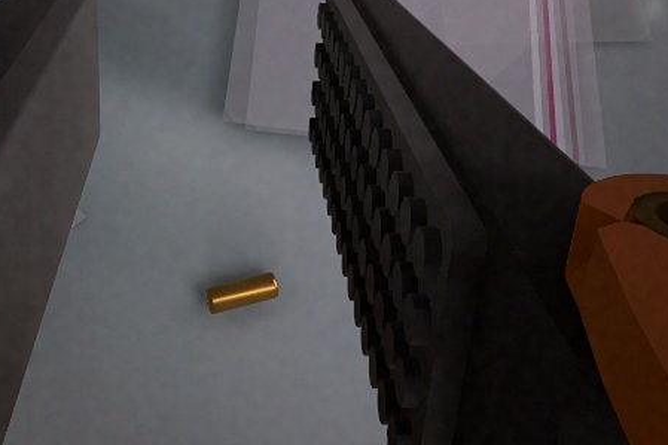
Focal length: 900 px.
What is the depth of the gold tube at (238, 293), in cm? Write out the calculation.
Real size ≈ 2.0 cm
Edge pixels: (206, 302), (277, 283)
Apparent size = √((277 - 206)² + (302 - 283)²) = 73 px
Distance = focal length × real size / apparent size = 900 × 2.0 / 73 = 24.7 cm
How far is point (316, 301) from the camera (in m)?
0.249
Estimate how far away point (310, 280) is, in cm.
25.1
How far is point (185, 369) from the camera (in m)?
0.238
